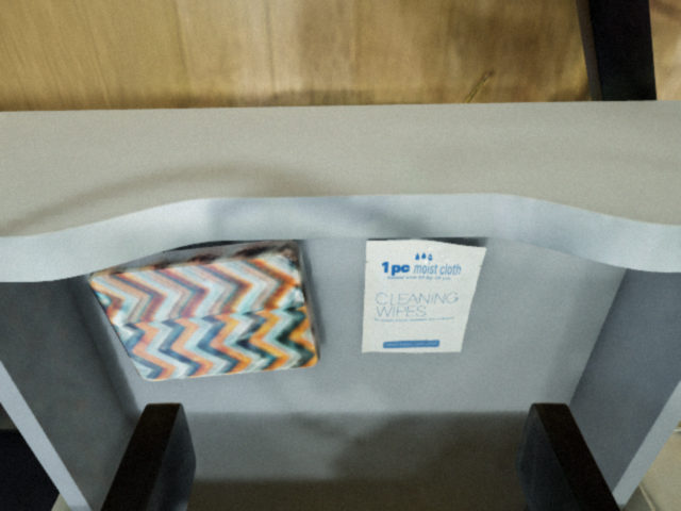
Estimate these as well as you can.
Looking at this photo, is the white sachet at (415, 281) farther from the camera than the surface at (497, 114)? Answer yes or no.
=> Yes
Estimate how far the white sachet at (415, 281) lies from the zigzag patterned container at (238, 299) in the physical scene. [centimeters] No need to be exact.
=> 9 cm or so.
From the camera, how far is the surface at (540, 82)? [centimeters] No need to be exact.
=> I'd say 79 cm.
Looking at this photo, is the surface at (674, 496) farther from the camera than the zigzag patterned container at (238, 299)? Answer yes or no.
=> Yes
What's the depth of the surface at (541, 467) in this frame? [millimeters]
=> Roughly 94 mm from the viewpoint.
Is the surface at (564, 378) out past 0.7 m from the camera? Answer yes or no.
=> No
